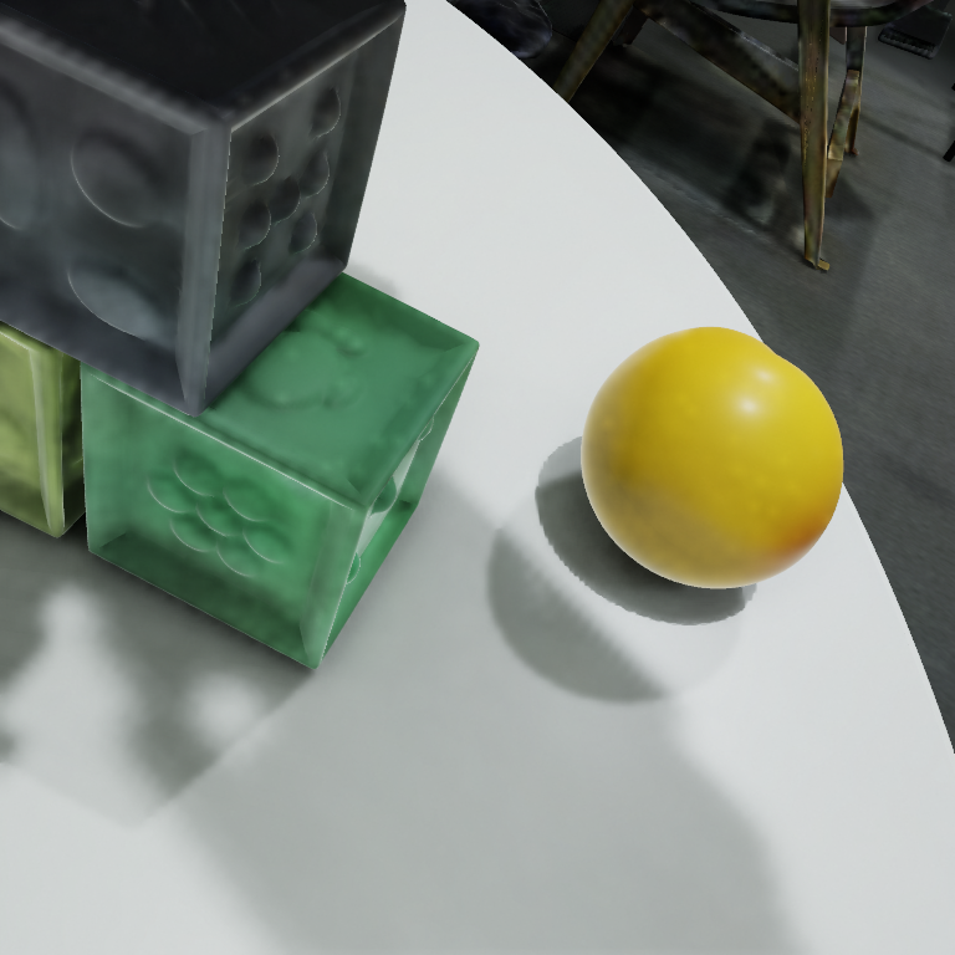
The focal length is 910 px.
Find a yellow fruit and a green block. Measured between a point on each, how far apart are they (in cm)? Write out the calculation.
Yellow fruit: pixel (675, 494), depth: about 19.3 cm
Green block: pixel (187, 500), depth: about 16.8 cm
Difference across the image: about 9.5 cm
Depth difference = 19.3 - 16.8 = 2.5 cm
Straight-line distance = sqrt(difference across the image^2 + depth difference^2) = sqrt(9.5^2 + 2.5^2) = 9.8 cm
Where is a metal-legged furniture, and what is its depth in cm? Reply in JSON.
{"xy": [838, 18], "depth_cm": 170.1}
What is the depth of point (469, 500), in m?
0.228
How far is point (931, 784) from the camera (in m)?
0.210
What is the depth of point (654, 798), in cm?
18.8
